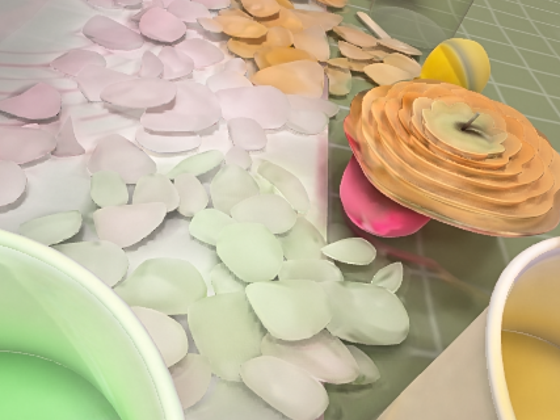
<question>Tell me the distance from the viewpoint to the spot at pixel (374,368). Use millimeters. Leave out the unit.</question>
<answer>151</answer>
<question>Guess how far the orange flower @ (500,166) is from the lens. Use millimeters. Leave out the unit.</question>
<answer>163</answer>
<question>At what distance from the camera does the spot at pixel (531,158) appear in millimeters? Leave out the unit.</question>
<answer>171</answer>
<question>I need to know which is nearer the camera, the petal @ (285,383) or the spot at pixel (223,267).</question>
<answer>petal @ (285,383)</answer>
